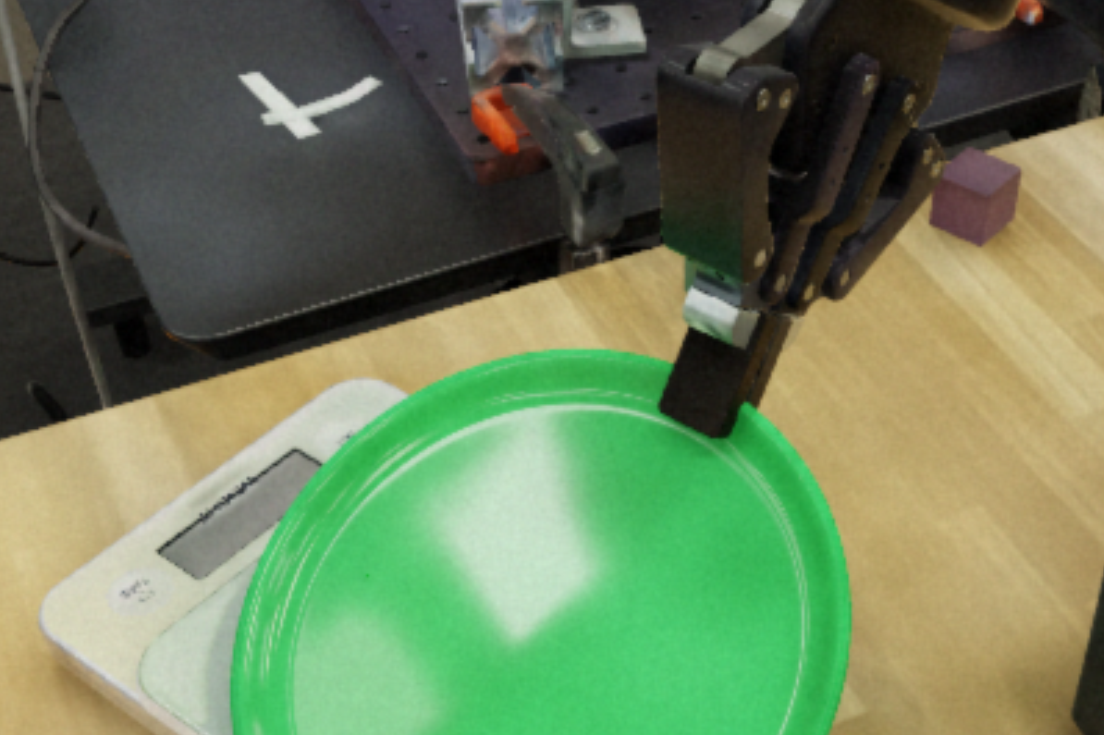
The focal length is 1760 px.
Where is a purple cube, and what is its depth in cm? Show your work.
Location: (983, 201)
Endpoints: (959, 238), (994, 155)
Apparent size = √((994 - 959)² + (238 - 155)²) = 90 px
True size ≈ 3.5 cm
Distance from the camera = focal length · true size / apparent size = 1760 · 3.5 / 90 = 68.4 cm
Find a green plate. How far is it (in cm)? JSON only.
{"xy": [517, 672], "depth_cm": 47.4}
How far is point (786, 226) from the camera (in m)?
0.46
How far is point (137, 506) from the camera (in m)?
0.61
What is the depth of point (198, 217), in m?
0.73
